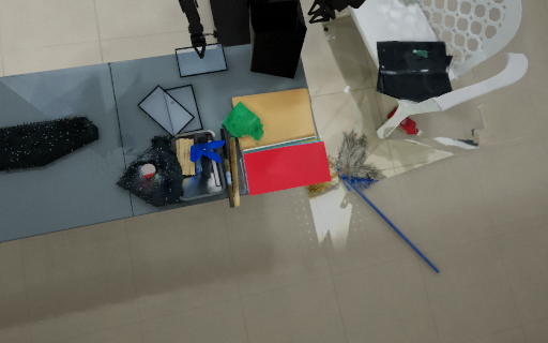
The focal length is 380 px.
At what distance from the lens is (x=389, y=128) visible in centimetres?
258.4

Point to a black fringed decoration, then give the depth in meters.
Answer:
[152, 188], 1.682 meters

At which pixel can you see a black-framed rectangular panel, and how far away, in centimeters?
(211,54), 187.5 centimeters

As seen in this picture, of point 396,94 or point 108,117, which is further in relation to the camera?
point 396,94

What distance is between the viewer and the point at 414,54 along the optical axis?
2358mm

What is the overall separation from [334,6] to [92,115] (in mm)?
1186

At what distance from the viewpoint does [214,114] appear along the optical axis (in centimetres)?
183.3

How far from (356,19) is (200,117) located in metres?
1.253

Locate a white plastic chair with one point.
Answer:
(376, 19)

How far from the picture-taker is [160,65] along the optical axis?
1.840 metres

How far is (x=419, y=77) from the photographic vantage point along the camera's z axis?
7.611 ft

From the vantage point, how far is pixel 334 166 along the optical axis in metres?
2.580

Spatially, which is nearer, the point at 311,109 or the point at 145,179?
the point at 145,179

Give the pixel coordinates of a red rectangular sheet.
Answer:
(261, 173)

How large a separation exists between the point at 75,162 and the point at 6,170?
288 mm

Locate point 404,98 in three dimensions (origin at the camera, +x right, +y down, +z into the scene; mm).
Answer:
(793, -447, 2287)

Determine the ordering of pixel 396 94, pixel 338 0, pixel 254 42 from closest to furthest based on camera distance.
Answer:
pixel 338 0 → pixel 254 42 → pixel 396 94

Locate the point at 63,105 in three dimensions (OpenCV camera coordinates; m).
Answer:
(-0.981, -0.307, 1.749)

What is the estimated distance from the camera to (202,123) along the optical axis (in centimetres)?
181.7

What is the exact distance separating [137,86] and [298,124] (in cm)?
79.9

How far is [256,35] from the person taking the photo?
157.9 centimetres
